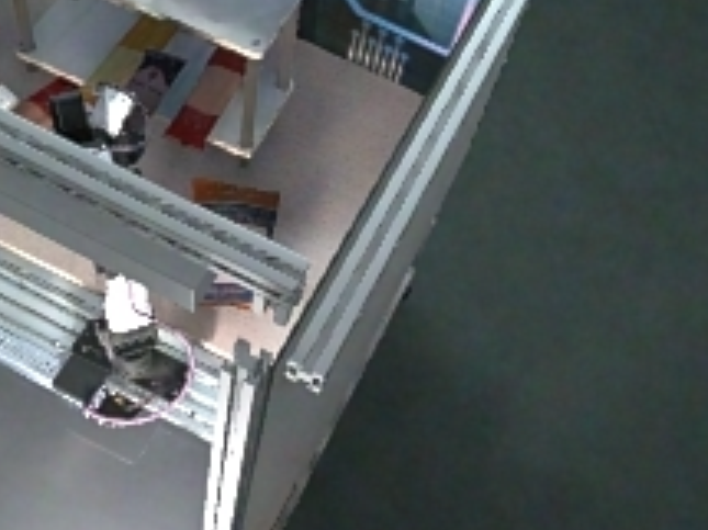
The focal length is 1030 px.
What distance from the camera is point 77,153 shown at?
780mm

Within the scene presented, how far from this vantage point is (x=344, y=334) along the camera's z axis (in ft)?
2.647

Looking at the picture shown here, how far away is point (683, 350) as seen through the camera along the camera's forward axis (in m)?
2.808

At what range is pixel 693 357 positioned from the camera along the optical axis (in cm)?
280.3

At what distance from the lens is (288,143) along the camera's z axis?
202.0 cm

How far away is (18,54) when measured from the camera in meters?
1.956

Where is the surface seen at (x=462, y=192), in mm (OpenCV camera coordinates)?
(313, -212, 2953)

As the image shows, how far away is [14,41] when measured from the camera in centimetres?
204.3

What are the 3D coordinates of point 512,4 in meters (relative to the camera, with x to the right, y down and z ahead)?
(0.158, -0.260, 1.005)

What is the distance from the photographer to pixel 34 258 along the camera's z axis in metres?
1.826

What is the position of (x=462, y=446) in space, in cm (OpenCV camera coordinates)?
(26.9, 43.9, 258.8)

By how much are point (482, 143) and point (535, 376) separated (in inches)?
29.19

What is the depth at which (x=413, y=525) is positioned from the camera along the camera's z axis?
8.131 ft
